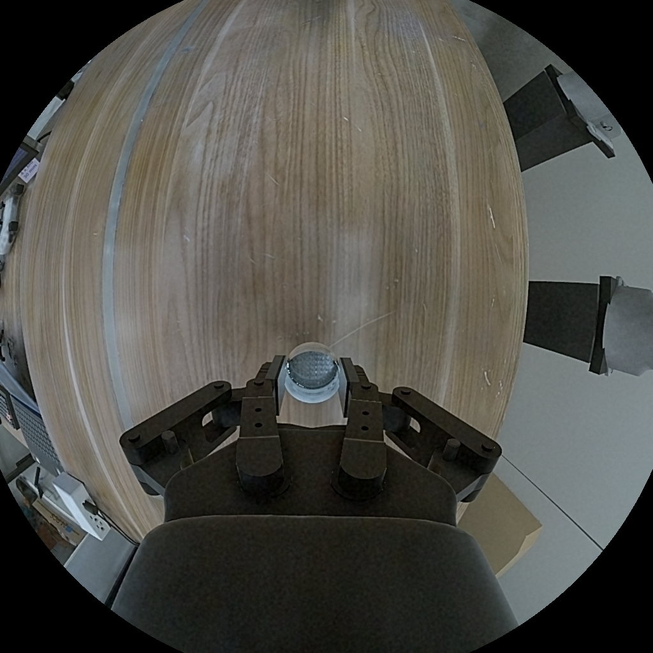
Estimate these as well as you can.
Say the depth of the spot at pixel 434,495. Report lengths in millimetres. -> about 51mm
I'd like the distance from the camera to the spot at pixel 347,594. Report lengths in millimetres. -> about 13mm
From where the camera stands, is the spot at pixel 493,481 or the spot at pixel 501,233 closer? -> the spot at pixel 501,233
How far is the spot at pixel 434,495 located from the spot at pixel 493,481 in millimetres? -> about 1502mm
